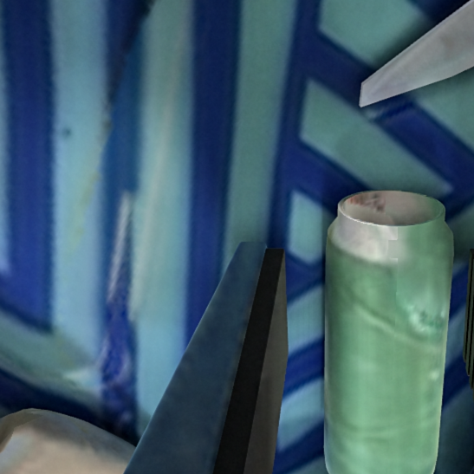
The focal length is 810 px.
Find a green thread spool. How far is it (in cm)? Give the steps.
Position in the image: (366, 448)
Edges: (325, 348), (446, 352)
Size in the image = √((446 - 325)² + (352 - 348)²) = 121 px
Real size ≈ 2.1 cm
Distance = focal length × real size / size in the image = 810 × 2.1 / 121 = 14.1 cm
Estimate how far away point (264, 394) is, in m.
0.10
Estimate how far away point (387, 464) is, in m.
0.14
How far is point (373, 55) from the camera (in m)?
0.13
